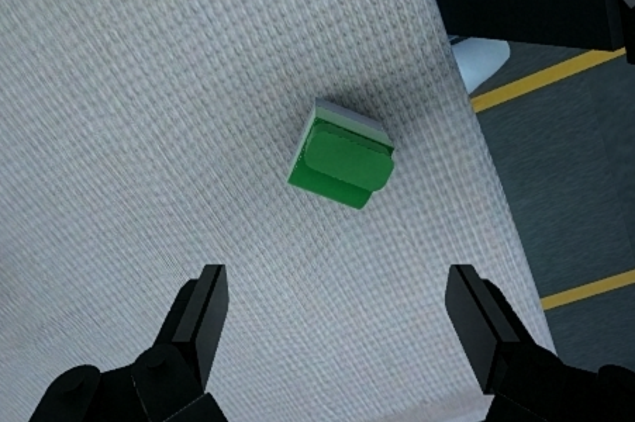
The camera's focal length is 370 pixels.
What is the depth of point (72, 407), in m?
0.085
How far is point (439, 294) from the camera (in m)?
0.405
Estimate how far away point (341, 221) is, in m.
0.375
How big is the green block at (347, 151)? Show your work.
Physical span ≈ 6.5 cm
Opposite edges: (329, 198), (359, 122)
Apparent span = √((359 − 329)² + (198 − 122)²) = 82 px
